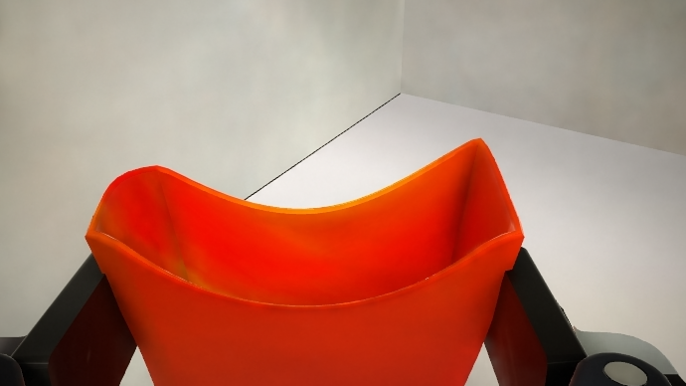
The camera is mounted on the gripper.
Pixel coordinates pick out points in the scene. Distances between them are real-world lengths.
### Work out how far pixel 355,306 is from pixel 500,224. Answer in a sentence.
A string stretched from pixel 355,306 to pixel 500,224 would measure 1.2 in.

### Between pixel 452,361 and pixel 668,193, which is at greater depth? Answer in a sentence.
Checking pixel 452,361 against pixel 668,193, the farther from the camera turns out to be pixel 668,193.

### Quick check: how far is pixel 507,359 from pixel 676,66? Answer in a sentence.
The 3D distance between pixel 507,359 and pixel 676,66 comes to 9.5 in.

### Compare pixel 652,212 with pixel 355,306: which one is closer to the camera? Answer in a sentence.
In the comparison between pixel 652,212 and pixel 355,306, the closer to the camera is pixel 355,306.

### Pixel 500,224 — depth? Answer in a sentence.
Along the camera's viewing axis, pixel 500,224 is 4.7 in out.

